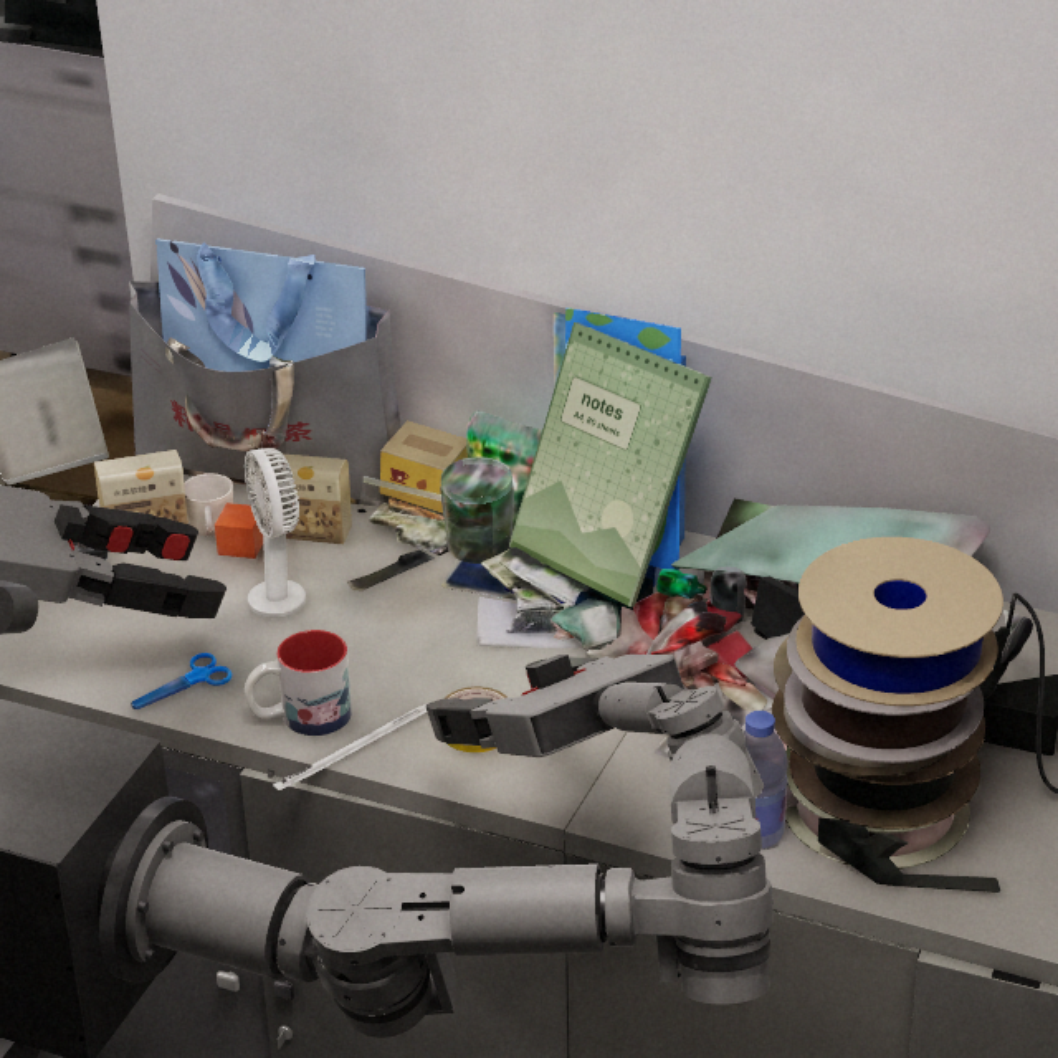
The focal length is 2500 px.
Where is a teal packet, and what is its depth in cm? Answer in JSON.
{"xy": [604, 617], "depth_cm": 301.0}
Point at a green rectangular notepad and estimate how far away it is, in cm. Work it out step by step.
Pixel: (633, 460)
Opposite edges: (567, 575), (643, 348)
Size in pixels = sqrt((643 - 567)^2 + (575 - 348)^2) = 239 px
Real size: about 29.8 cm
Distance from the camera = focal length * real size / size in pixels = 2500 * 29.8 / 239 = 311.7 cm
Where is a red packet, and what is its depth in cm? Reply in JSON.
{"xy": [681, 638], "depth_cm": 289.8}
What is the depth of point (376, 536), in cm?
322.2
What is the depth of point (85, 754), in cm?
223.9
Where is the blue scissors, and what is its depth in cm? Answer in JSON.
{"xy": [179, 685], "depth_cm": 296.0}
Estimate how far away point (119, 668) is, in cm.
300.1
